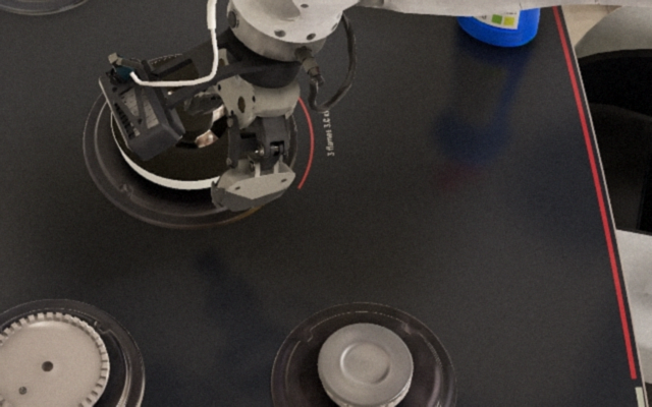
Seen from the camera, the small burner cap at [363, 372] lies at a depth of 1.31 m.
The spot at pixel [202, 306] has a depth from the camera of 1.37 m.
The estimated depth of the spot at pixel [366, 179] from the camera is 1.45 m.
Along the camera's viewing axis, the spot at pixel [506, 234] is 1.43 m out.
